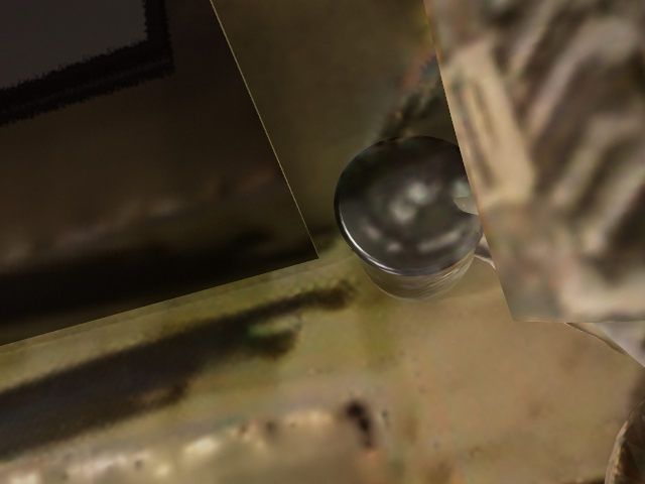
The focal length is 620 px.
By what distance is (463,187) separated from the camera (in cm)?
17.2

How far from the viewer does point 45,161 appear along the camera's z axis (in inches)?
4.90

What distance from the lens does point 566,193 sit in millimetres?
117

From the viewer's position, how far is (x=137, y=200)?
14.6cm

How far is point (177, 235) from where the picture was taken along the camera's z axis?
166 millimetres

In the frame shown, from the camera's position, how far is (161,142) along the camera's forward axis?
12.8 cm

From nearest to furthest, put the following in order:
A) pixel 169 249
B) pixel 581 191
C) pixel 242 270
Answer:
1. pixel 581 191
2. pixel 169 249
3. pixel 242 270

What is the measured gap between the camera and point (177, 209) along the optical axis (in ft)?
0.504

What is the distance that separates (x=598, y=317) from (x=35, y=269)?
13.7 centimetres

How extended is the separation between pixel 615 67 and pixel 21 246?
0.139m

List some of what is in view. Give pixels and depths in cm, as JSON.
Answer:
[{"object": "dark grey cylinder", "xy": [404, 220], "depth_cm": 17.2}]

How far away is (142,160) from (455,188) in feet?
0.280

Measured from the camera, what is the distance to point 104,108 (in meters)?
0.114

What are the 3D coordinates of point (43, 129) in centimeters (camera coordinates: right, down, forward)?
(-5.2, -2.1, 11.6)

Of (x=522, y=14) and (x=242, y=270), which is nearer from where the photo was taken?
(x=522, y=14)

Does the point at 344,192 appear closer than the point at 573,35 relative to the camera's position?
No

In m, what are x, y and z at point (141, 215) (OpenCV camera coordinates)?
(-0.045, -0.007, 0.152)
